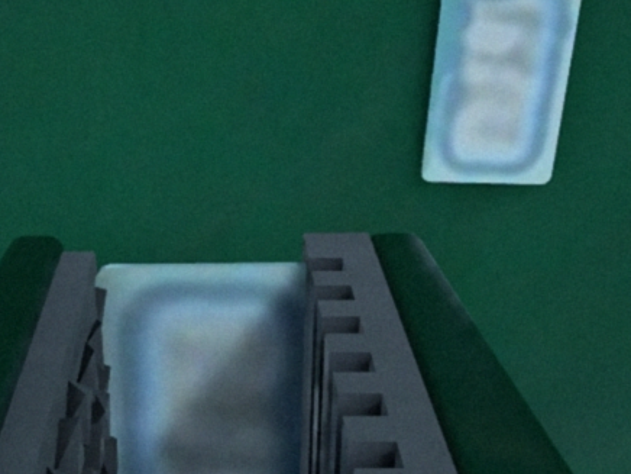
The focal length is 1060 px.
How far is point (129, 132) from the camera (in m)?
0.122
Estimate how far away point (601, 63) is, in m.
0.117
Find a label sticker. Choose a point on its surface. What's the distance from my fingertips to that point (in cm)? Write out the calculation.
Where the fingertips would meet: at (214, 399), depth ≈ 7.1 cm
Label sticker: at (511, 94), depth ≈ 11.7 cm
Ahead = object depth - fingertip depth = 11.7 - 7.1 = 4.6 cm
Right of the fingertips ≈ 3.5 cm
Down from the fingertips ≈ -2.9 cm
Distance = √(ahead² + right² + down²) = √(4.6² + 3.5² + (-2.9)²) = 6.5 cm
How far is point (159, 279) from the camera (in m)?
0.065
